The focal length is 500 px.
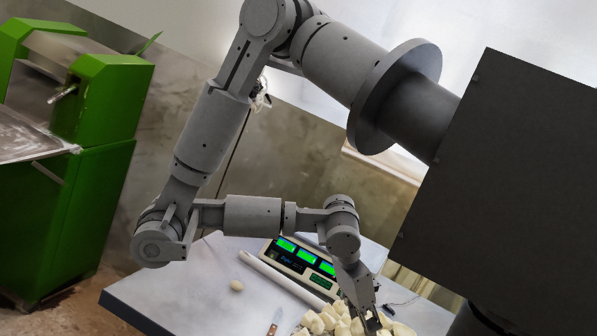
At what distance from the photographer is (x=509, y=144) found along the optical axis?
0.52 metres

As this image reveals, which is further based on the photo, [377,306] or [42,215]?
[42,215]

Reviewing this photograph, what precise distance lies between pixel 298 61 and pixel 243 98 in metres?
0.10

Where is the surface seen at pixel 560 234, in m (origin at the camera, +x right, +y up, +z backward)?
(0.272, -0.069, -0.512)

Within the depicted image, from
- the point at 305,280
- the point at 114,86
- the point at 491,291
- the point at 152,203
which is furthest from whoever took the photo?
the point at 114,86

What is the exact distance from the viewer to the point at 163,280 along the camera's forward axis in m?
1.27

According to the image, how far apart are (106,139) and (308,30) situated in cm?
167.4

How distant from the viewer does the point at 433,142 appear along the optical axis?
0.57 metres

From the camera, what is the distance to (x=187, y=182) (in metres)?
0.75

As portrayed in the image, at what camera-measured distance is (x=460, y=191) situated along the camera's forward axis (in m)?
0.54

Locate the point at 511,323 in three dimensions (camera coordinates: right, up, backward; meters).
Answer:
(0.241, -0.175, -0.563)

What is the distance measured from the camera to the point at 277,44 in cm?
69.7

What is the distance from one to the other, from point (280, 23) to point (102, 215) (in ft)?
6.28

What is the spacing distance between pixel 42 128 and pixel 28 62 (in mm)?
279

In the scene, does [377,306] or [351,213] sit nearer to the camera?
[351,213]

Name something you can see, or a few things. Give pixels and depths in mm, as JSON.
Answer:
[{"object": "green dough rolling machine", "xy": [73, 146], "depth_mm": 1932}, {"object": "white pipe", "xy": [273, 276], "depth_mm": 1454}, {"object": "knife", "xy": [271, 331], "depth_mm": 1219}]

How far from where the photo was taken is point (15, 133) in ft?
6.19

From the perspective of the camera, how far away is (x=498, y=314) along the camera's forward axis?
0.55m
